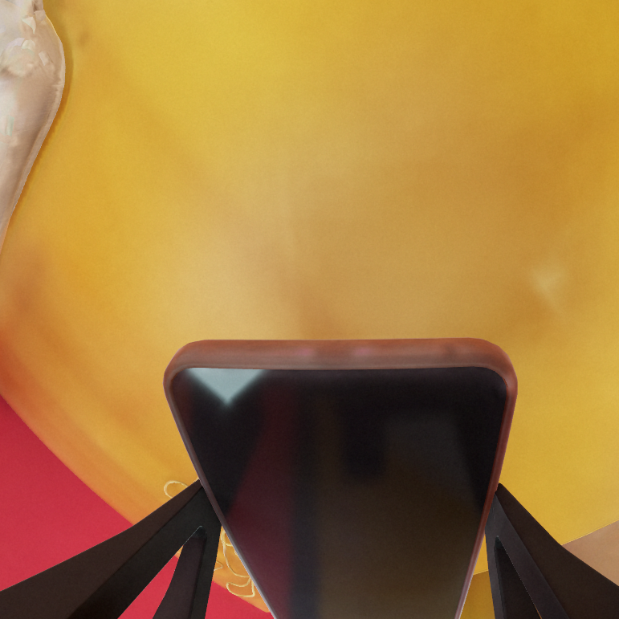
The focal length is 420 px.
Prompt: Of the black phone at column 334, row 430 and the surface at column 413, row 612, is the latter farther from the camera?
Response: yep

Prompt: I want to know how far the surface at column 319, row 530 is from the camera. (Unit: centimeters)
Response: 10.9 centimeters

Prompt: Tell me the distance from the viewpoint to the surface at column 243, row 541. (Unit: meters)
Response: 0.118 meters

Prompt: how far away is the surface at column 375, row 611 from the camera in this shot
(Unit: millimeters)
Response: 135 millimeters

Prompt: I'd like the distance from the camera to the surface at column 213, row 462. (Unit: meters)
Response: 0.100 meters

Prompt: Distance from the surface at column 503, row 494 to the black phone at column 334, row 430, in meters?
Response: 0.047 meters

